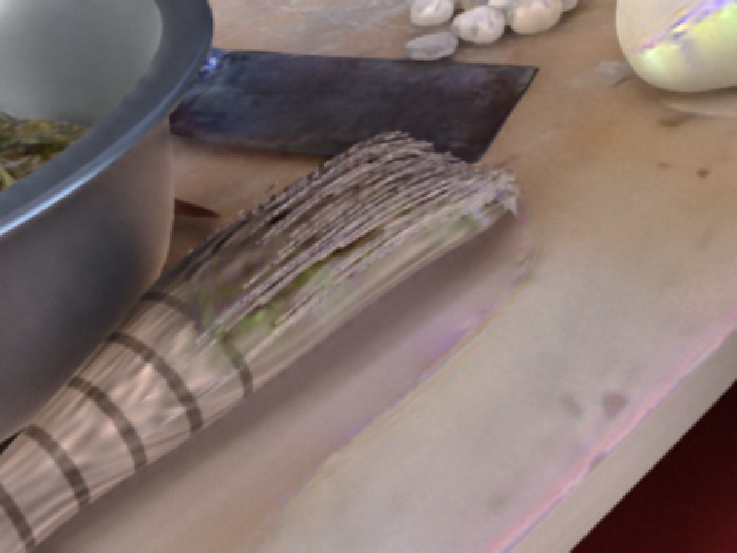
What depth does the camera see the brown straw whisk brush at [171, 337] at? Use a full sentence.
Along the camera's viewing axis, the brown straw whisk brush at [171, 337] is 38.9 centimeters out.

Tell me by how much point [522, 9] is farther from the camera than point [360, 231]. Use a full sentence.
Subtracting the depth of point [360, 231] from that of point [522, 9] gives 21.7 centimeters.

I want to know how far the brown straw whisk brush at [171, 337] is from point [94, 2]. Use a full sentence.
As the crow flies, the brown straw whisk brush at [171, 337] to point [94, 2] is 20.4 centimeters.

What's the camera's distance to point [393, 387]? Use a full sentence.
Along the camera's viewing axis, point [393, 387] is 41.0 centimeters out.

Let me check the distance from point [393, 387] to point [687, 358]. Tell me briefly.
Straight-line distance, point [393, 387] to point [687, 358]: 10.1 centimeters.

